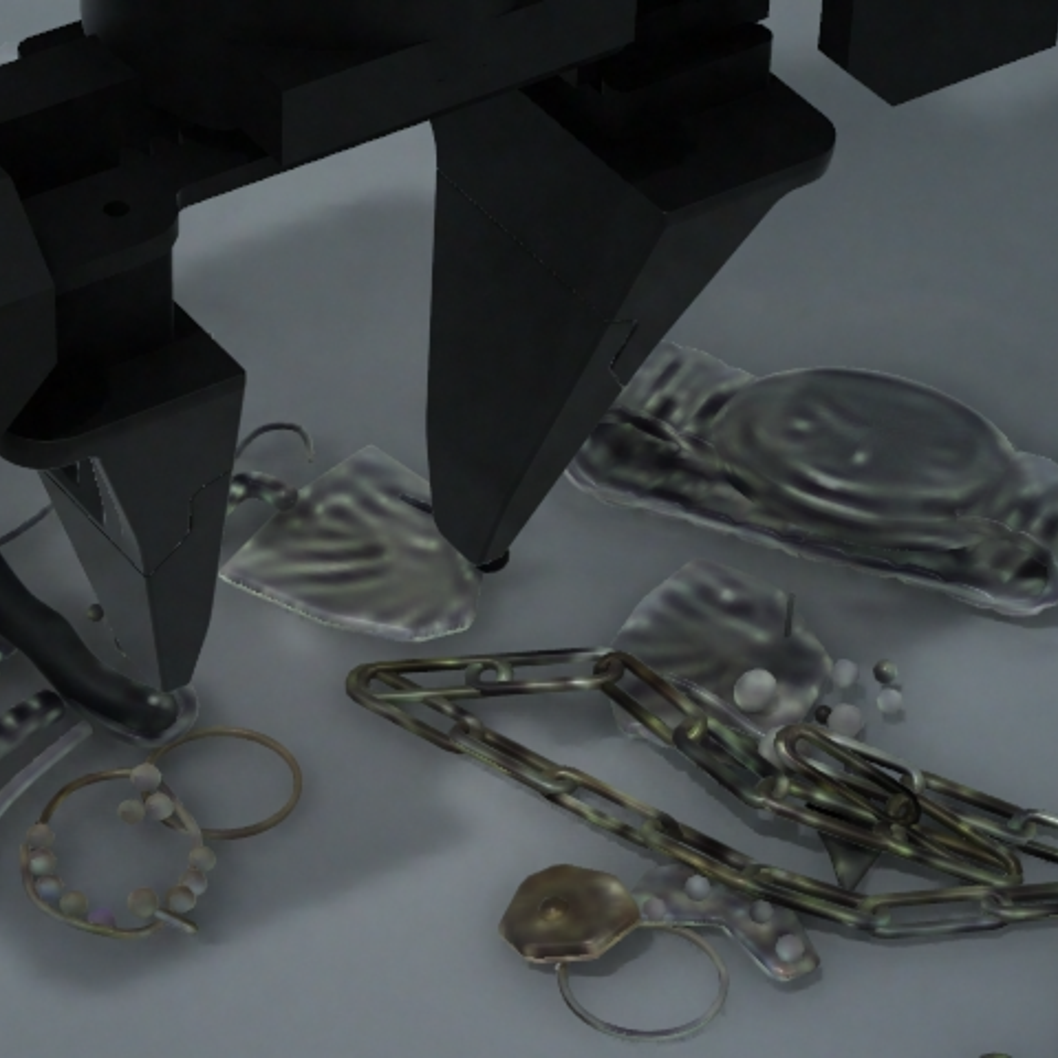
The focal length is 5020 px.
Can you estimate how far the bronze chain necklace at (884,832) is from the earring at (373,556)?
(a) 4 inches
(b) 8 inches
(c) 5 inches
a
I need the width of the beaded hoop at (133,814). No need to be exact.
1 inch
